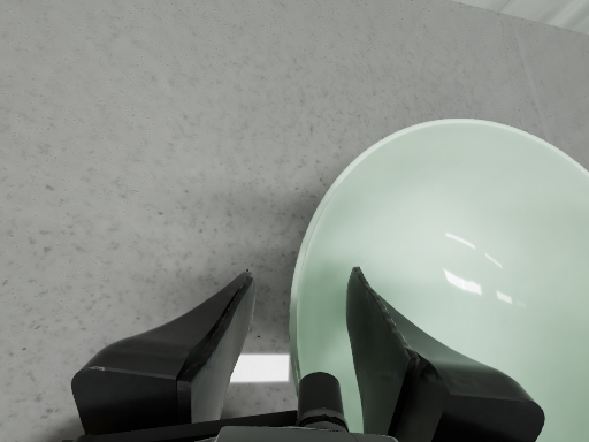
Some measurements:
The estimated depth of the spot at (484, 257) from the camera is 18.6cm.
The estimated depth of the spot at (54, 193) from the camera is 18.1cm.
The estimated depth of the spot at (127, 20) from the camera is 22.4cm.
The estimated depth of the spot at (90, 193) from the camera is 18.4cm.
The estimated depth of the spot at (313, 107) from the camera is 23.0cm.
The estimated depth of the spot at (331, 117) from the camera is 23.0cm.
